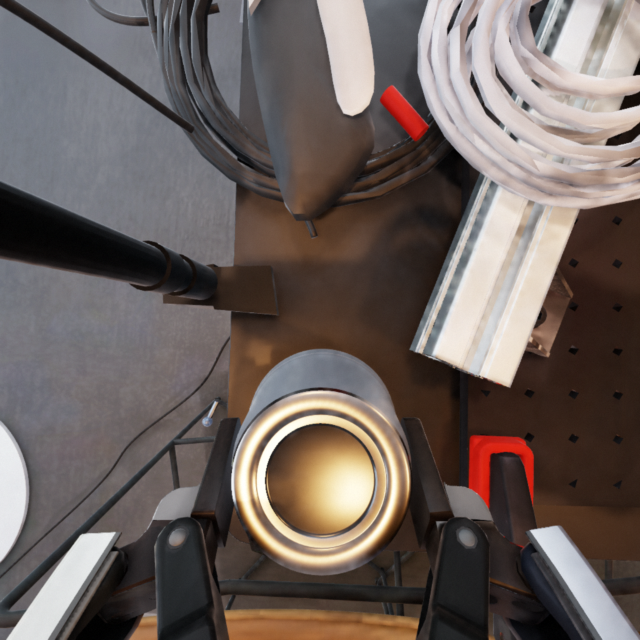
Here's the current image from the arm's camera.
the metal cup located at column 305, row 455 measured width: 5.5cm
the metal cup located at column 305, row 455 range from camera: 10.1cm
the metal cup located at column 305, row 455 estimated length: 8.8cm
